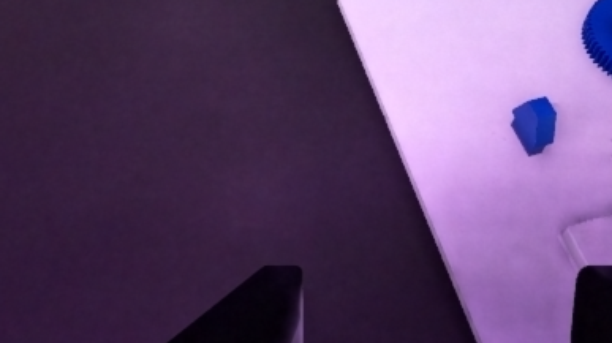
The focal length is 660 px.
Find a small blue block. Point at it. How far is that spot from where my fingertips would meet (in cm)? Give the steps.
Where the fingertips would meet: pixel (436, 314), depth ~ 7.1 cm
Small blue block: pixel (525, 124), depth ~ 30.0 cm
Forward = object depth - fingertip depth = 30.0 - 7.1 = 22.9 cm
Right of the fingertips ~ 8.5 cm
Down from the fingertips ~ -1.3 cm
Total distance = sqrt(forward**2 + right**2 + down**2) = sqrt(22.9**2 + 8.5**2 + (-1.3)**2) = 24.5 cm
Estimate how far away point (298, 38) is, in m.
0.35
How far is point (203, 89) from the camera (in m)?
0.34
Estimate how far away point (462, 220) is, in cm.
28.8
